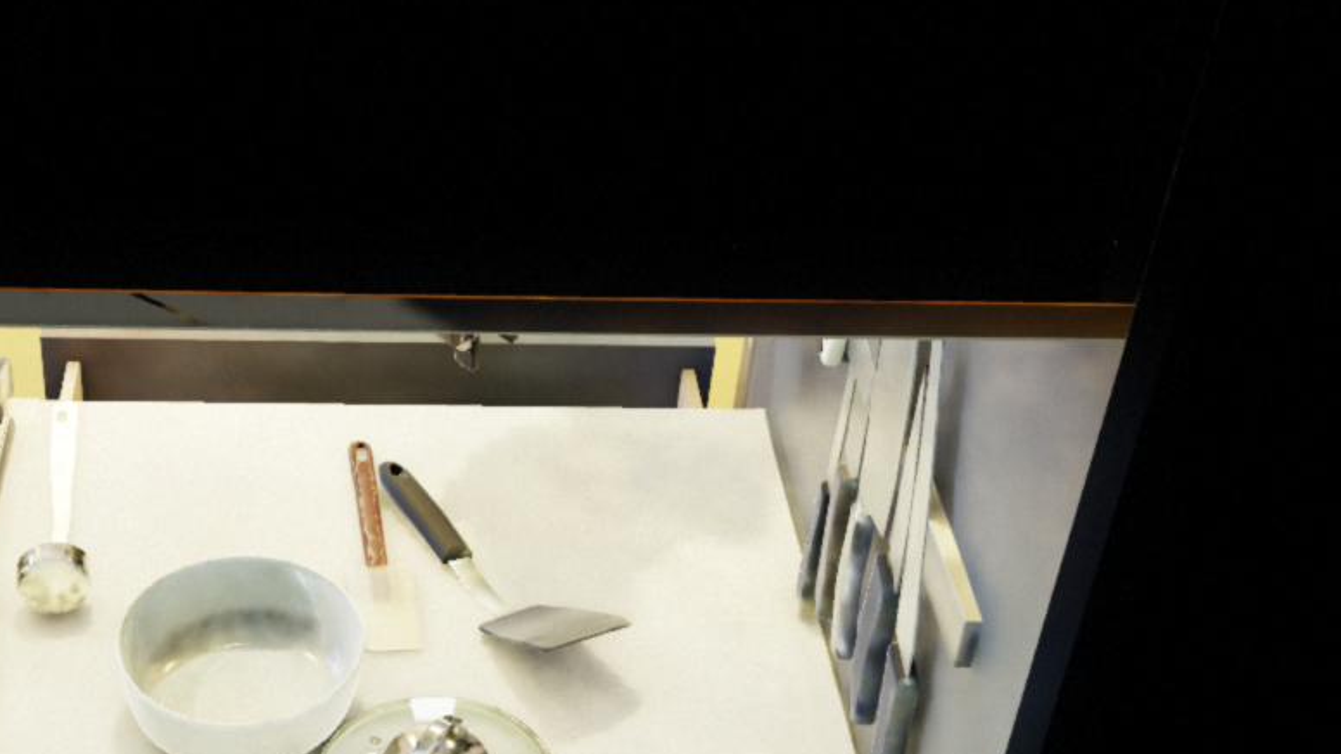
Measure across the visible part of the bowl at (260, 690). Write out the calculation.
Actual size ≈ 17.8 cm
Edges: (117, 663), (362, 663)
Size in pixels = 362 − 117 = 245 px
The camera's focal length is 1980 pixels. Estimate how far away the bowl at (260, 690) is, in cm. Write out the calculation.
Distance from the camera = focal length × actual size ÷ size in pixels = 1980 × 17.8 ÷ 245 = 143.9 cm
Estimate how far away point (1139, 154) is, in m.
0.893
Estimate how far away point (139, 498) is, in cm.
164.5
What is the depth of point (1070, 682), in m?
1.118
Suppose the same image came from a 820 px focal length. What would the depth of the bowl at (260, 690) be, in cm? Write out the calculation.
Distance from the camera = focal length × actual size ÷ size in pixels = 820 × 17.8 ÷ 245 = 59.6 cm
